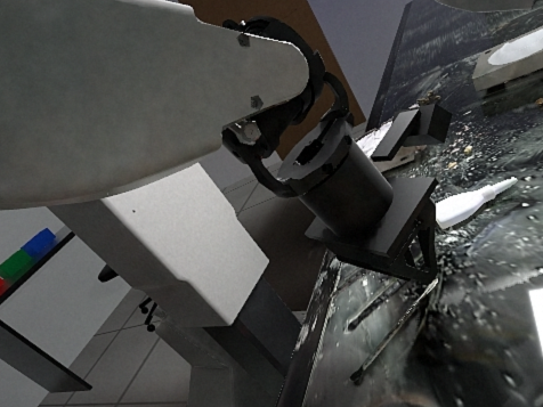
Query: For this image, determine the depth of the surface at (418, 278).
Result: 12.2 in.
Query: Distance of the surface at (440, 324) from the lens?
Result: 12.1 in.
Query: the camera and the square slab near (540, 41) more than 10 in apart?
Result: Yes.
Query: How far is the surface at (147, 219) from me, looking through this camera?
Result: 22.1 in.
